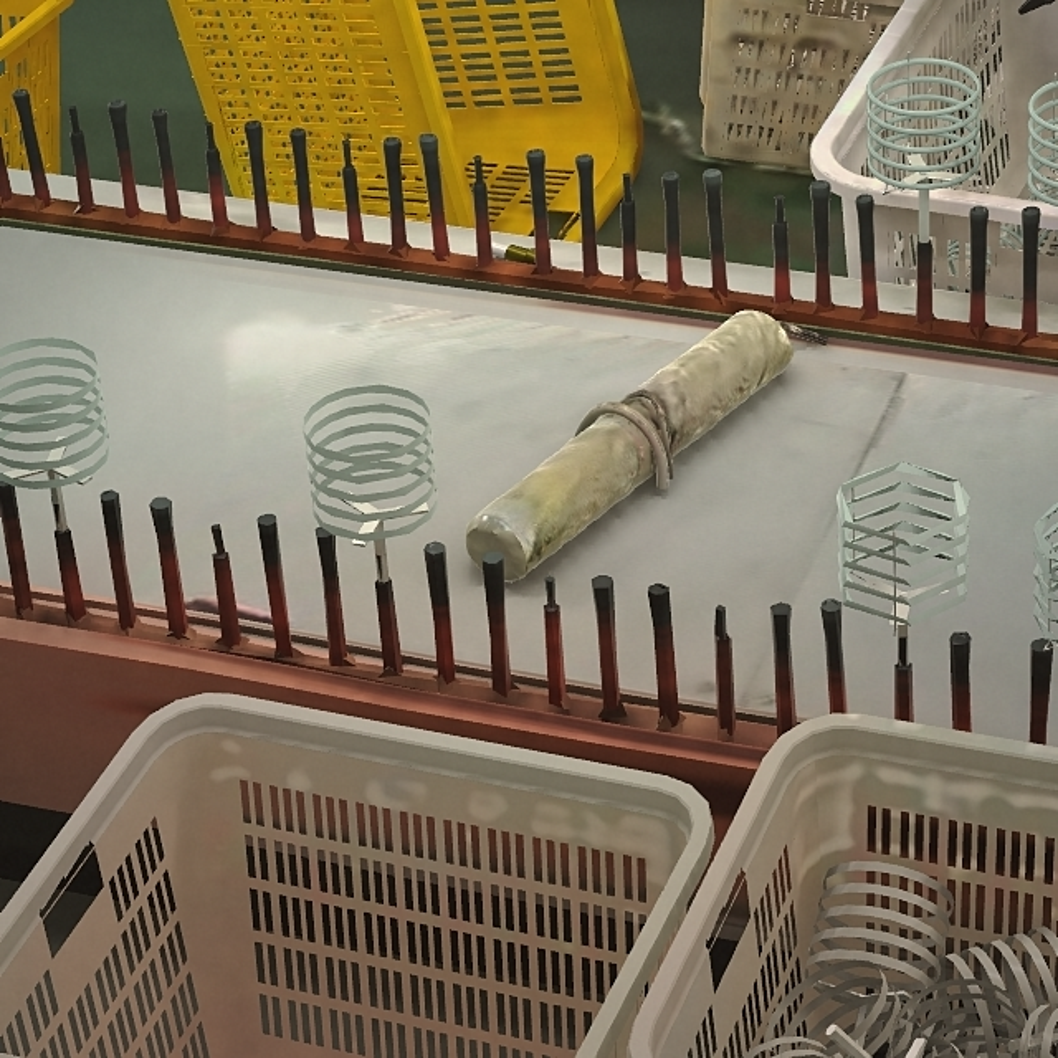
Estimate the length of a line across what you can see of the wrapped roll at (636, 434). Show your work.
Actual size ≈ 9.3 cm
Opposite edges: (607, 401), (672, 474)
Size in the image = √((672 − 607)² + (474 − 401)²) = 98 px
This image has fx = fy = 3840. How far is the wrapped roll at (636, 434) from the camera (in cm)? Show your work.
Depth = focal length × actual size / size in the image = 3840 × 9.3 / 98 = 364.4 cm
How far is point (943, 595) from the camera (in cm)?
349.3
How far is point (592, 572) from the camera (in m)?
3.557
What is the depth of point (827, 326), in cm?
386.8
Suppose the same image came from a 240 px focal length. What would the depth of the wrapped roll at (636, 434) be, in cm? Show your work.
Depth = focal length × actual size / size in the image = 240 × 9.3 / 98 = 22.8 cm
